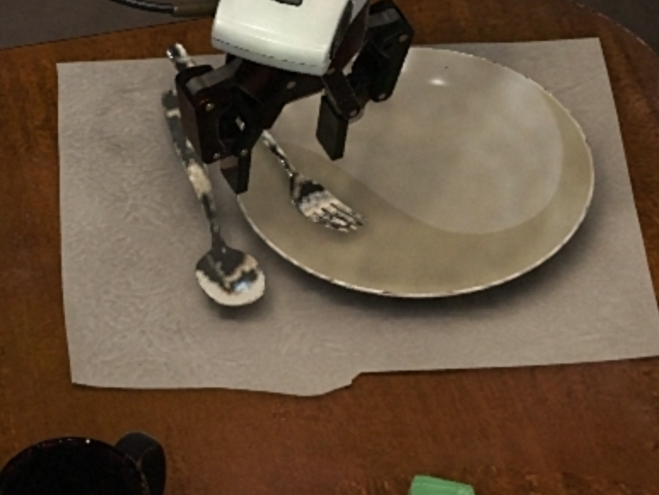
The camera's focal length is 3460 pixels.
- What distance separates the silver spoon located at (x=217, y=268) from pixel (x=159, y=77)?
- approx. 0.18 m
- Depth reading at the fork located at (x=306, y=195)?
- approx. 2.10 m
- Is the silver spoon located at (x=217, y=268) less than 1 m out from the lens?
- no
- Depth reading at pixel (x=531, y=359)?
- approx. 2.02 m
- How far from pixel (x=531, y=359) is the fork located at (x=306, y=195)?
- approx. 0.18 m
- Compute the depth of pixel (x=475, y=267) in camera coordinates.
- approx. 2.06 m
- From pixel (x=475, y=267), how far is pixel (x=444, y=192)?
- approx. 0.07 m
